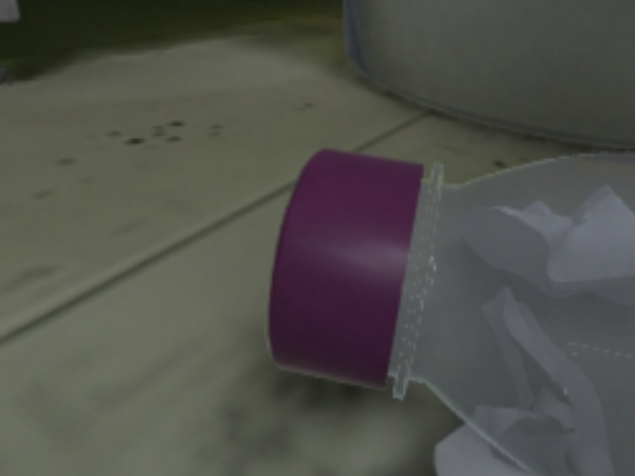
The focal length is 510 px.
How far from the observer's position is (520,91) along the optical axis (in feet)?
0.69

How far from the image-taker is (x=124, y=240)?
0.15 metres

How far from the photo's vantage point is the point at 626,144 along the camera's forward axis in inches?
8.26

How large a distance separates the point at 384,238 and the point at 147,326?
0.07 m

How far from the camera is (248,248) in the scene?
0.15 meters

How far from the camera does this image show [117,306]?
0.417 feet

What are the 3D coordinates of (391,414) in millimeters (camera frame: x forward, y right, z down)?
(101, 15, 33)

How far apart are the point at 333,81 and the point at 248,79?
1.91 inches

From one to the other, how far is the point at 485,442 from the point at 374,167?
45 mm

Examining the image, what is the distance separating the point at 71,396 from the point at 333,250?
0.07 m

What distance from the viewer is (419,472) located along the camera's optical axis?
0.298 ft

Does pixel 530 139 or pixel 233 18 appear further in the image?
pixel 233 18

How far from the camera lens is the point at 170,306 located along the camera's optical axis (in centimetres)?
12.7

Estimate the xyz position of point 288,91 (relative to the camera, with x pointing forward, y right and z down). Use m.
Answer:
(0.271, -0.013, -0.080)

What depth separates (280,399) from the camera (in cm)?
10.4
